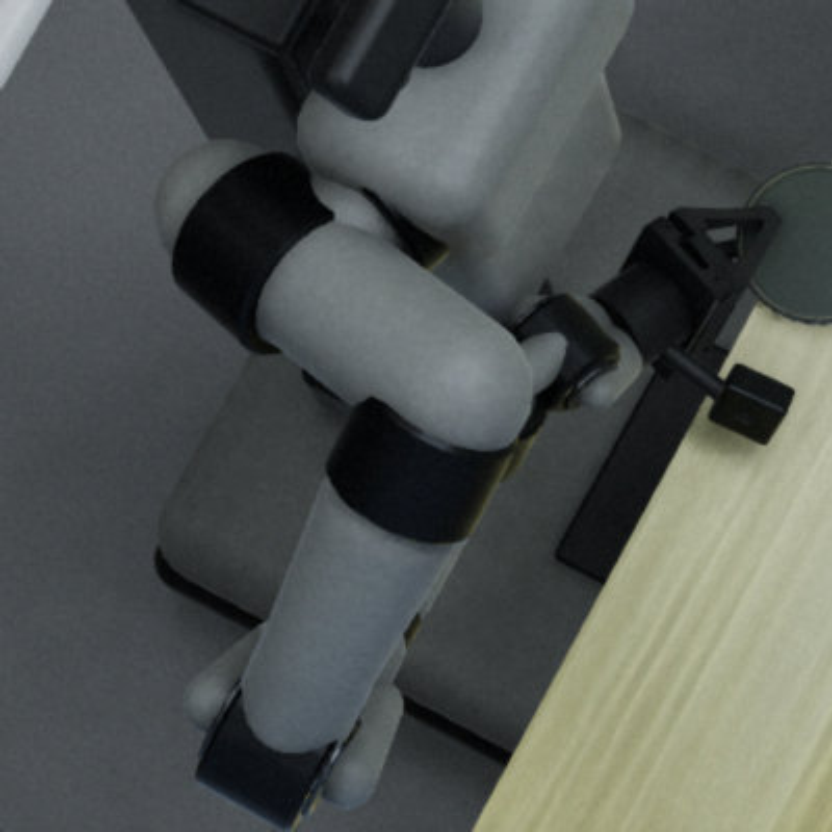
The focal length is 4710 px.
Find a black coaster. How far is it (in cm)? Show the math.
Location: (830, 269)
Opposite edges: (821, 162), (830, 324)
Size in the image = sqrt((830 - 821)^2 + (324 - 162)^2) = 162 px
True size ≈ 10.6 cm
Distance from the camera = focal length * true size / size in the image = 4710 * 10.6 / 162 = 308.2 cm
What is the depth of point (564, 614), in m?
3.498
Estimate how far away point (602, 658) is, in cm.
293.0
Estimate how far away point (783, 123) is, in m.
3.766
